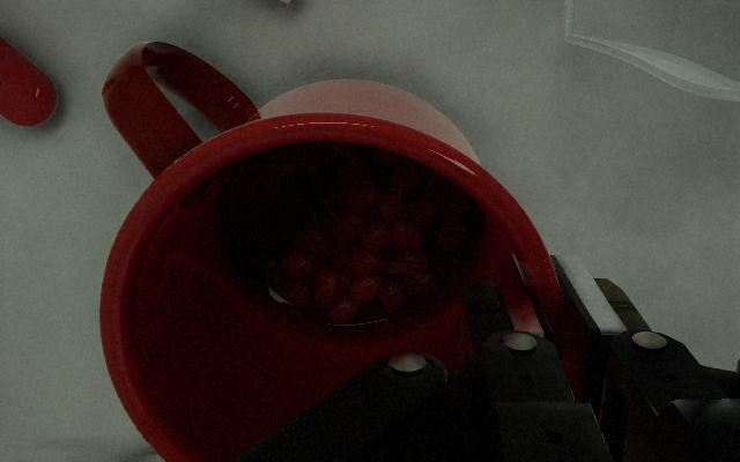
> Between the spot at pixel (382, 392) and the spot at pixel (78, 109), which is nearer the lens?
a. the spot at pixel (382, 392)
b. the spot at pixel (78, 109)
a
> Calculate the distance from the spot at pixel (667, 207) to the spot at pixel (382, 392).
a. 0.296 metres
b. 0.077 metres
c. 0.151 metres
c
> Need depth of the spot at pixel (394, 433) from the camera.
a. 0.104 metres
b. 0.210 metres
a
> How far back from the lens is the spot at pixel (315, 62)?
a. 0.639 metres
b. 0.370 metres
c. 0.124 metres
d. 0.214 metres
d
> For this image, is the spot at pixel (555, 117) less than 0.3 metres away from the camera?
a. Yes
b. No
a
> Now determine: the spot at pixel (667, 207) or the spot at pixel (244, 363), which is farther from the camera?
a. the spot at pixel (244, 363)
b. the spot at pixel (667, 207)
b
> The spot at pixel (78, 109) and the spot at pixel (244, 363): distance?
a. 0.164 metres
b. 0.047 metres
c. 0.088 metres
c
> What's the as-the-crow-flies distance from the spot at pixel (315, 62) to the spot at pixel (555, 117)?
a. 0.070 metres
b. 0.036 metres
a
